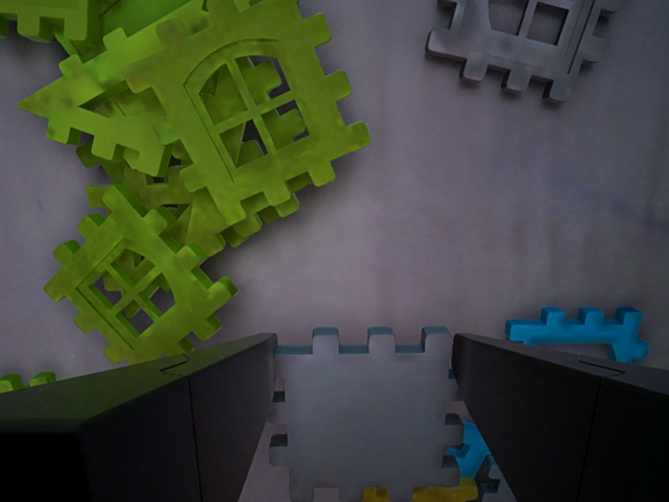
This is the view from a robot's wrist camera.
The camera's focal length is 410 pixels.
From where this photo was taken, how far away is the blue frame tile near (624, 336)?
15.4 cm
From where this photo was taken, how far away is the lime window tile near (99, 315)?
13.6 cm
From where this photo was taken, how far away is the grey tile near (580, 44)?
12.6 cm
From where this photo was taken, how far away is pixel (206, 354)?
7.4 cm
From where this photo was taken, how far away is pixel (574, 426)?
6.1 cm
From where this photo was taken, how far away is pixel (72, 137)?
12.1 cm
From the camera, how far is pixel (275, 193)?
11.8 cm
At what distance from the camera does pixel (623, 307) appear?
15.6 cm
